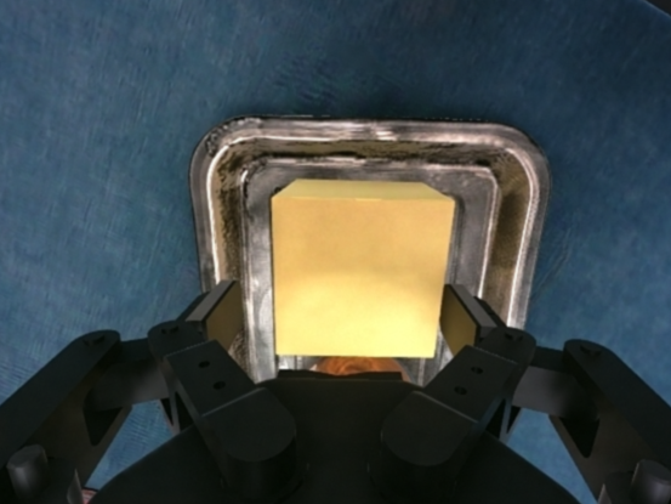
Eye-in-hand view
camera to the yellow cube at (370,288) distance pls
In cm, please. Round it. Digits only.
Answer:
14
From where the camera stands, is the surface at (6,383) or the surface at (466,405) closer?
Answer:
surface at (466,405)
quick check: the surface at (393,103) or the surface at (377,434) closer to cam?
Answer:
surface at (377,434)
